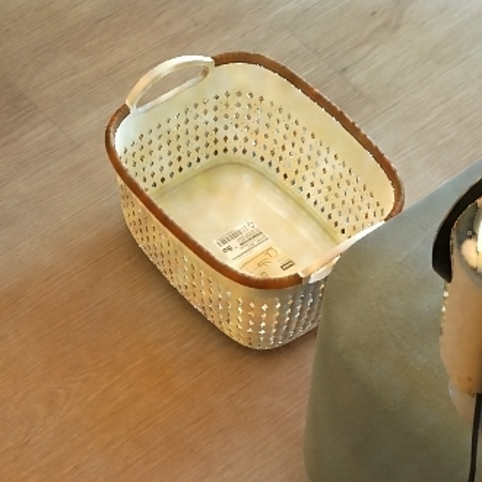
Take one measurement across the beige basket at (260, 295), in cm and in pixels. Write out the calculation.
Actual span ≈ 25.4 cm
Edge pixels: (166, 277), (320, 92)
Span in pixels = √((320 - 166)² + (277 - 92)²) = 241 px
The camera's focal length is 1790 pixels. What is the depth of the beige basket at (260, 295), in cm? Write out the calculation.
Distance = focal length × actual span / span in pixels = 1790 × 25.4 / 241 = 188.7 cm
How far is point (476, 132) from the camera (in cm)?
207.8
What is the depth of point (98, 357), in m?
1.868
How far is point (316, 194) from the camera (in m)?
1.971
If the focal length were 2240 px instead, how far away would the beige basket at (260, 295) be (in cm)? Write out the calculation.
Distance = focal length × actual span / span in pixels = 2240 × 25.4 / 241 = 236.1 cm
